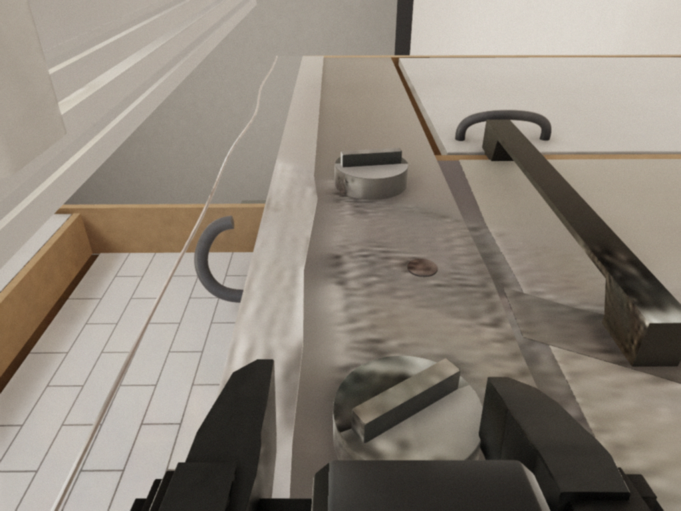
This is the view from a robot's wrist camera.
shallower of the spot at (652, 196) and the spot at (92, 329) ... the spot at (652, 196)
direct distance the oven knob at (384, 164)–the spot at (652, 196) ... 5.9 inches
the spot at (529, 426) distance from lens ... 4.2 inches
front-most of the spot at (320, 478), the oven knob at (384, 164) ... the spot at (320, 478)
